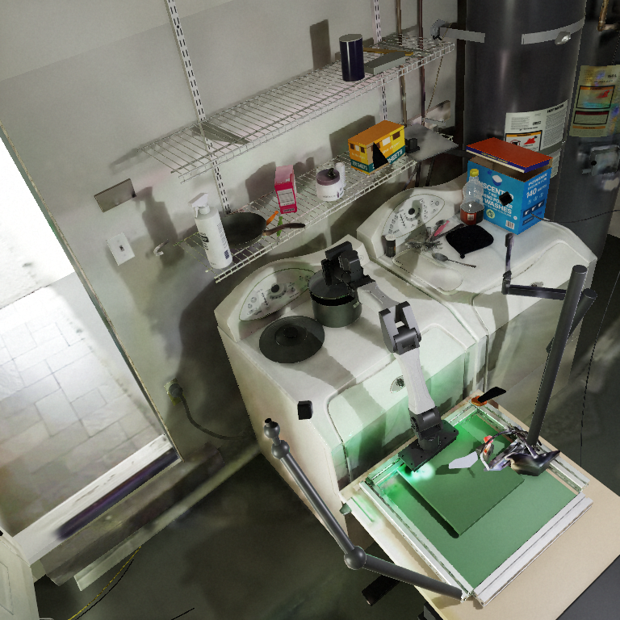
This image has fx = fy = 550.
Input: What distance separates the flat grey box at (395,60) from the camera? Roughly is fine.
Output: 6 ft
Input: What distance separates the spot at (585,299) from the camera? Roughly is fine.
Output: 5 ft
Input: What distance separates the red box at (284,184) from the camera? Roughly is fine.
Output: 7 ft
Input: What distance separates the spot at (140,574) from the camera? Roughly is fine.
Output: 8 ft
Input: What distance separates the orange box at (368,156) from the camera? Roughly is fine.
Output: 7 ft
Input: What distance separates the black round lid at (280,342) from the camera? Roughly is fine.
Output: 7 ft
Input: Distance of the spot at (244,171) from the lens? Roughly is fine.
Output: 7 ft
